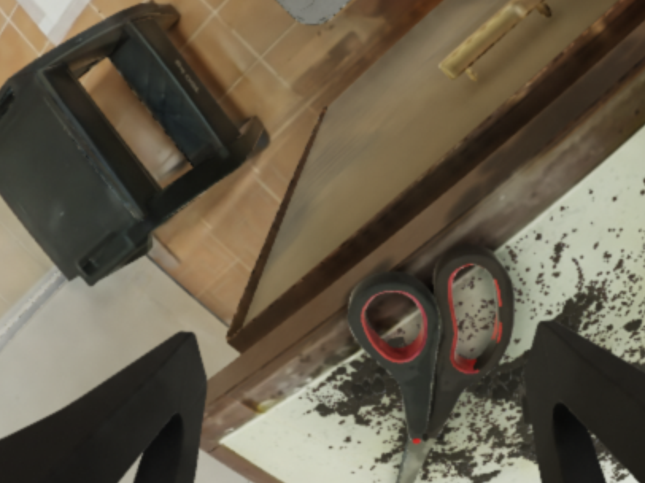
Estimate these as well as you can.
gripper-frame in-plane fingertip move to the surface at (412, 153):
0.037m right, then 0.055m down
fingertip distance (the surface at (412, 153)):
0.255m
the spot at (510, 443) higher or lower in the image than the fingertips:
lower
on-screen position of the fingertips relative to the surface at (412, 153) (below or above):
below
